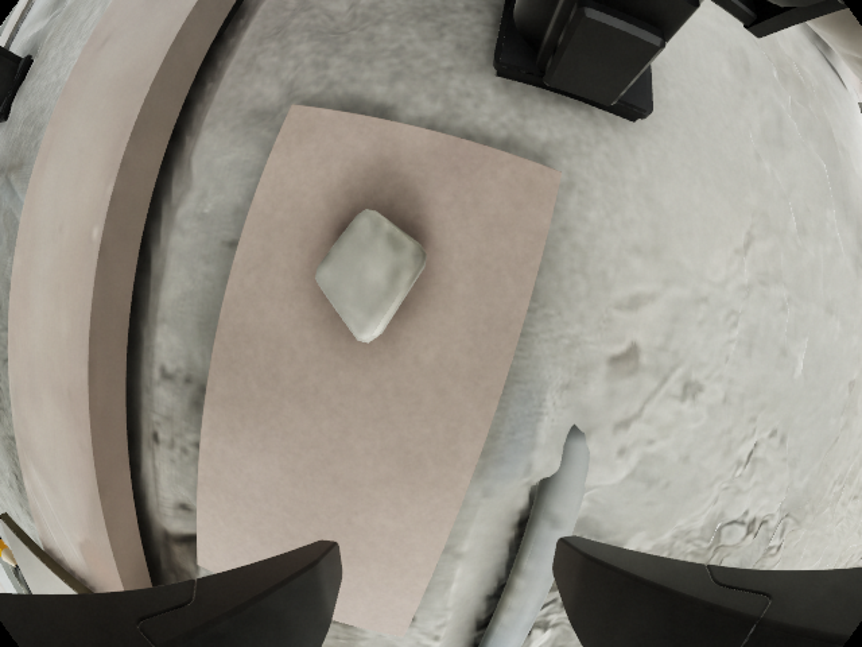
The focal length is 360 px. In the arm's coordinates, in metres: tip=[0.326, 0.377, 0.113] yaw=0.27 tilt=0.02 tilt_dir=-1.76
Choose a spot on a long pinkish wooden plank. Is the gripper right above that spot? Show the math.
Long pinkish wooden plank: at (81, 423)
Going straight down, the gripper lands at: (444, 471)
Error right in the picture ≈ -0.132 m
Error up in the picture ≈ 0.014 m
Picture right, in the arm's axes = (cos(yaw), sin(yaw)) = (cos(0.27), sin(0.27)) = (0.964, 0.267)
Picture up, in the arm's axes = (-sin(yaw), cos(yaw)) = (-0.267, 0.964)
Move = error right × picture right + error up × picture up = -0.132 × (0.964, 0.267) + 0.014 × (-0.267, 0.964) = (-0.131, -0.022) m
New position = tip + move = (0.326, 0.377) + (-0.131, -0.022) = (0.195, 0.355) m
Length of the move = √((-0.131)² + (-0.022)²) = 0.133 m
Lined up (within 0.02 m)? 0.133 ≥ 0.02, so no
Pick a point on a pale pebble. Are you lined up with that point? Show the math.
Pale pebble: at (371, 248)
Going straight down, the gripper lands at: (444, 471)
Error right in the picture ≈ -0.019 m
Error up in the picture ≈ 0.069 m
Picture right, in the arm's axes = (cos(yaw), sin(yaw)) = (cos(0.27), sin(0.27)) = (0.964, 0.267)
Picture up, in the arm's axes = (-sin(yaw), cos(yaw)) = (-0.267, 0.964)
Move = error right × picture right + error up × picture up = -0.019 × (0.964, 0.267) + 0.069 × (-0.267, 0.964) = (-0.037, 0.061) m
New position = tip + move = (0.326, 0.377) + (-0.037, 0.061) = (0.289, 0.438) m
Length of the move = √((-0.037)² + 0.061²) = 0.071 m
Lined up (within 0.02 m)? 0.071 ≥ 0.02, so no
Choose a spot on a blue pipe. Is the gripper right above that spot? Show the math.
Blue pipe: at (516, 600)
Going straight down, the gripper lands at: (444, 471)
Error right in the picture ≈ 0.031 m
Error up in the picture ≈ -0.066 m
Picture right, in the arm's axes = (cos(yaw), sin(yaw)) = (cos(0.27), sin(0.27)) = (0.964, 0.267)
Picture up, in the arm's axes = (-sin(yaw), cos(yaw)) = (-0.267, 0.964)
Move = error right × picture right + error up × picture up = 0.031 × (0.964, 0.267) + (-0.066) × (-0.267, 0.964) = (0.048, -0.055) m
New position = tip + move = (0.326, 0.377) + (0.048, -0.055) = (0.374, 0.322) m
Length of the move = √(0.048² + (-0.055)²) = 0.073 m
Lined up (within 0.02 m)? 0.073 ≥ 0.02, so no
